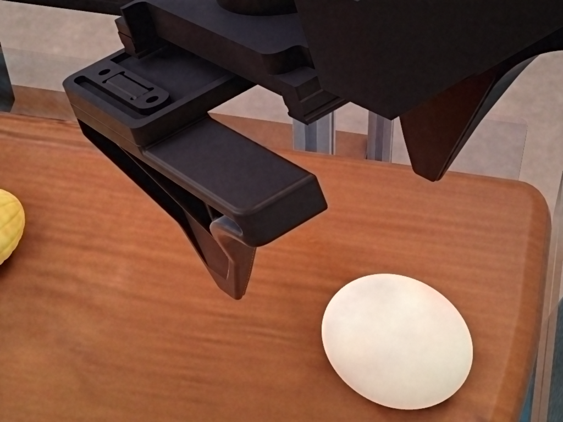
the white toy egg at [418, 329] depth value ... 461 mm
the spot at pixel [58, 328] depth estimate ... 512 mm
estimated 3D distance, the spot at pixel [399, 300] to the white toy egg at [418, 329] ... 12 mm
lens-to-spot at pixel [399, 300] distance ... 466 mm
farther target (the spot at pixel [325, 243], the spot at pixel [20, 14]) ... the spot at pixel [20, 14]
